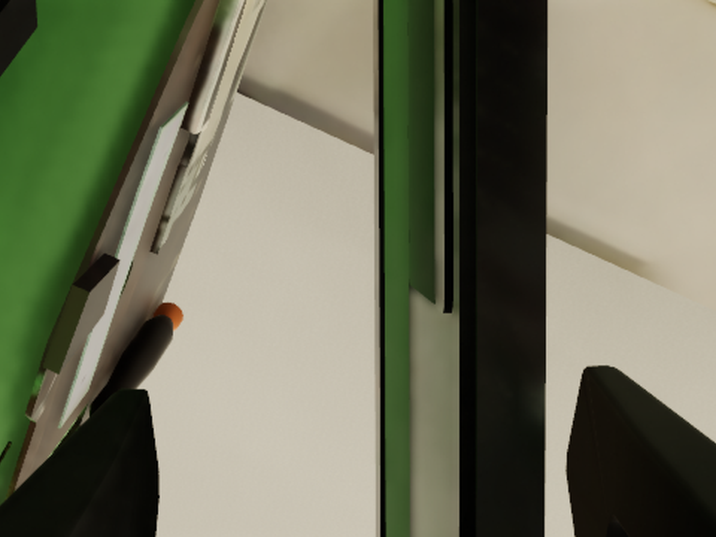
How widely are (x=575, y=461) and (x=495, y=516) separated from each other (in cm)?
2.9

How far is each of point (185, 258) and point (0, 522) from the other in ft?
5.32

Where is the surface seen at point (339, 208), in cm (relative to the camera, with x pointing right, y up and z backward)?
(-2.9, 9.4, -159.1)

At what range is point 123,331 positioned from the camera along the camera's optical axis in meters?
0.38

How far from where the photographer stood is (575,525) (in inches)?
4.05

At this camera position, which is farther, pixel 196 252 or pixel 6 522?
pixel 196 252

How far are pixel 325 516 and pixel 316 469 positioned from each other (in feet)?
0.34

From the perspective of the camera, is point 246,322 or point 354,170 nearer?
point 354,170

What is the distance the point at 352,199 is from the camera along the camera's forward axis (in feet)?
5.19

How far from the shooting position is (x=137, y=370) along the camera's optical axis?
0.39 meters

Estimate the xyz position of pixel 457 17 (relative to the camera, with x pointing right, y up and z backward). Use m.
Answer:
(0.007, 0.019, -0.076)

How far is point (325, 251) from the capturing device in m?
1.63

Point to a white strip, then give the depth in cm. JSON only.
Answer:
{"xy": [136, 228], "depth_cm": 30.9}

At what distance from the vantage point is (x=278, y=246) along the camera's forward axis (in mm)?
1637

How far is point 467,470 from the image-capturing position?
7.7cm

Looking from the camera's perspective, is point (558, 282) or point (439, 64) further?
point (558, 282)

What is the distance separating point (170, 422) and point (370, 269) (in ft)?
1.60

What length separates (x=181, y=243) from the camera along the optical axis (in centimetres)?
42.6
